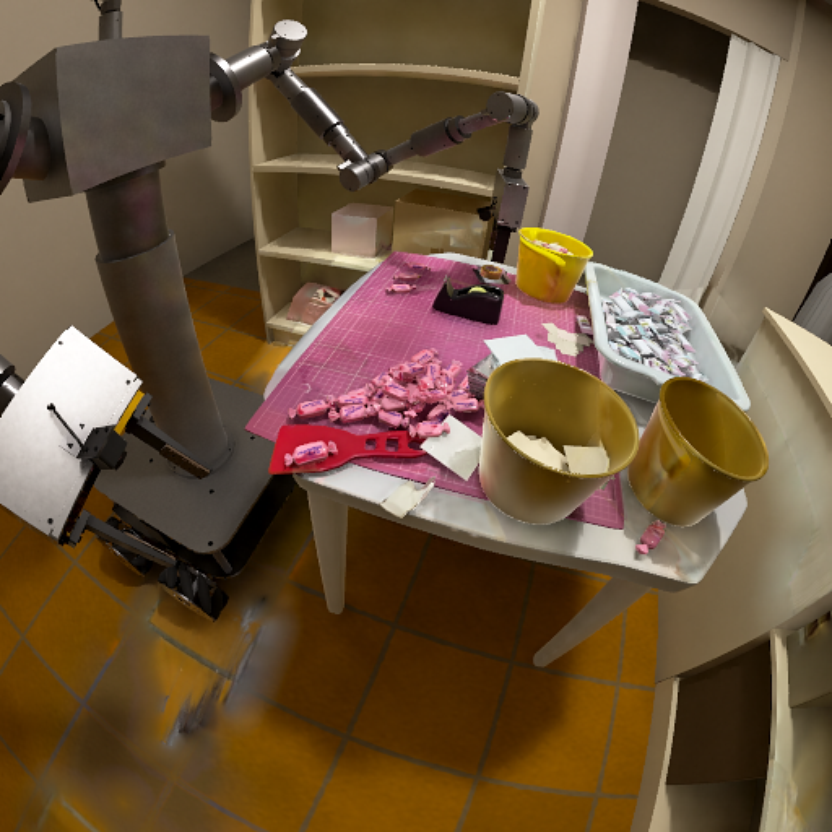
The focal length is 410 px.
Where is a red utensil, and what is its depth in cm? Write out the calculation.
Pixel: (351, 444)
Opposite edges: (273, 449), (412, 449)
Apparent size = 412 − 273 = 139 px
Real size ≈ 15.9 cm
Distance from the camera = focal length × real size / apparent size = 410 × 15.9 / 139 = 46.9 cm
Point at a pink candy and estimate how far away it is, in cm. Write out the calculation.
Pixel: (312, 455)
Opposite edges: (284, 460), (336, 447)
Apparent size = √((336 − 284)² + (460 − 447)²) = 54 px
Real size ≈ 5.8 cm
Distance from the camera = focal length × real size / apparent size = 410 × 5.8 / 54 = 44.0 cm
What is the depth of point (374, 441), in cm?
45.9
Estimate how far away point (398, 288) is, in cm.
72.0
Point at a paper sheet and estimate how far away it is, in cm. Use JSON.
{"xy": [463, 441], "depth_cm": 47.1}
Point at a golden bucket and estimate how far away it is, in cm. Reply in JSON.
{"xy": [707, 441], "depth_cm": 44.9}
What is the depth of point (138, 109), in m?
0.369
